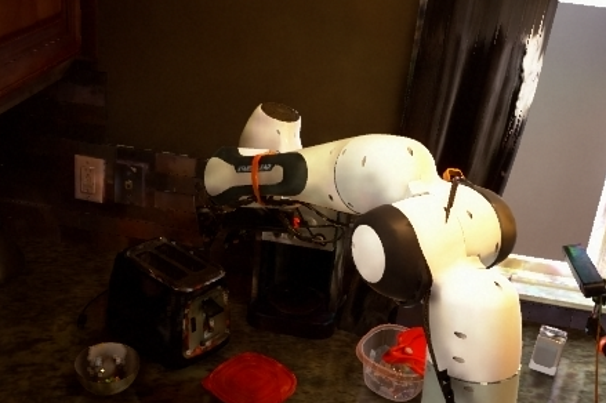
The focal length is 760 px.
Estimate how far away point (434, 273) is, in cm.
87.0
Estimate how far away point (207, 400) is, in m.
1.474
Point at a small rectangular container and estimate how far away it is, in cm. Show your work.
Location: (550, 345)
Opposite edges: (541, 372), (554, 328)
Size in the image = √((554 - 541)² + (372 - 328)²) = 46 px
Actual size ≈ 10.2 cm
Depth = focal length × actual size / size in the image = 760 × 10.2 / 46 = 168.5 cm
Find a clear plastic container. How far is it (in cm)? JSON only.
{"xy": [409, 384], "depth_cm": 148.6}
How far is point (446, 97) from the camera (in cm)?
163.4
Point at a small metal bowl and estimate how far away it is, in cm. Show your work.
Location: (86, 369)
Opposite edges: (74, 369), (139, 369)
Size in the image = 139 - 74 = 65 px
Actual size ≈ 12.1 cm
Depth = focal length × actual size / size in the image = 760 × 12.1 / 65 = 141.5 cm
